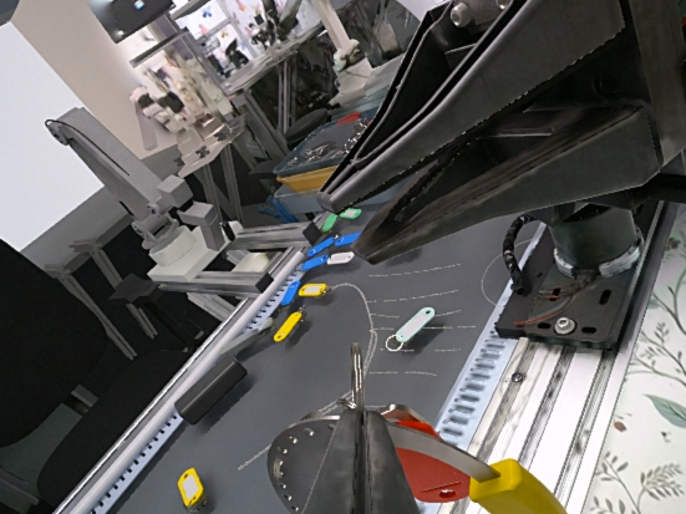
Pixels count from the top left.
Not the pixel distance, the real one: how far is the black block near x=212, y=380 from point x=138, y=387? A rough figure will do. approximately 96 centimeters
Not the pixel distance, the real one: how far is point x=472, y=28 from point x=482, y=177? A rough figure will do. approximately 5 centimeters
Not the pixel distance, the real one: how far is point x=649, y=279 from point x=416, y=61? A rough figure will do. approximately 33 centimeters
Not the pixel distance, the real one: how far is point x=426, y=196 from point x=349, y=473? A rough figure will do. approximately 9 centimeters
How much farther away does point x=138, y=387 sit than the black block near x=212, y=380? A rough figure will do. approximately 82 centimeters
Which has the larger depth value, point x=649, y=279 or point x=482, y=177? point x=649, y=279
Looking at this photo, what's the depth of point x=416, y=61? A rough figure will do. approximately 14 centimeters
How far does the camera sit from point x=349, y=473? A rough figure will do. approximately 8 centimeters
